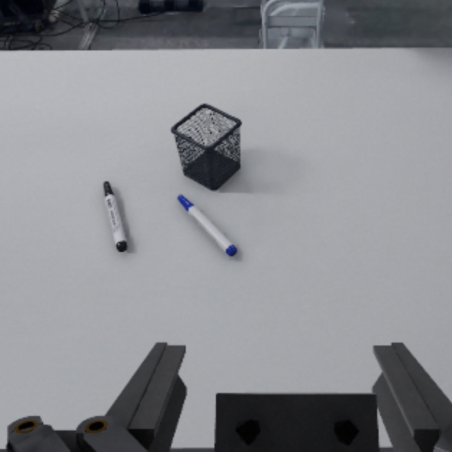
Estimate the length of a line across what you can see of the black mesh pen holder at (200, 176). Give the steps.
True span ~ 12.7 cm
Edge pixels: (204, 186), (207, 103)
Span in pixels = sqrt((207 - 204)**2 + (186 - 103)**2) = 83 px
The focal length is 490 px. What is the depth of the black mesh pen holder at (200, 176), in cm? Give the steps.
Depth = focal length * true span / span in pixels = 490 * 12.7 / 83 = 75.0 cm
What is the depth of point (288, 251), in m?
0.676
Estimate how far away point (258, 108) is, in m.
0.885
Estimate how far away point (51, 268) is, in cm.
66.0
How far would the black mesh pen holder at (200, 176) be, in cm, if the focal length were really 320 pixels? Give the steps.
Depth = focal length * true span / span in pixels = 320 * 12.7 / 83 = 49.0 cm
